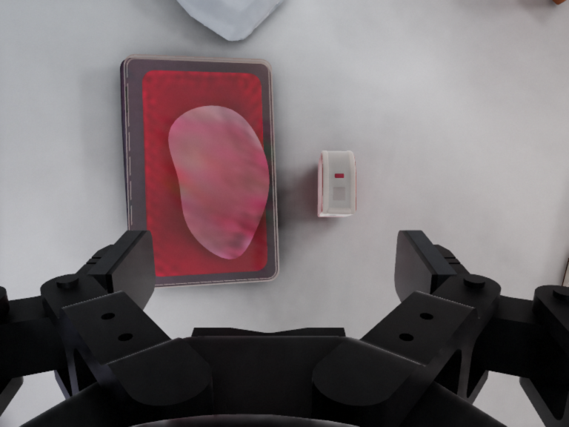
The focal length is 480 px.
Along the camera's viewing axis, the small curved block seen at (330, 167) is 22.6 centimetres out.
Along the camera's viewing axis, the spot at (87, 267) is 13.5 centimetres out.
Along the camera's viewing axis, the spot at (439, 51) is 31.1 centimetres out.
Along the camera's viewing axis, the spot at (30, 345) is 10.9 centimetres out.
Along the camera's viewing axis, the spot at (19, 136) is 25.5 centimetres out.
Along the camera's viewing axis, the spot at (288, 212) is 28.6 centimetres out.
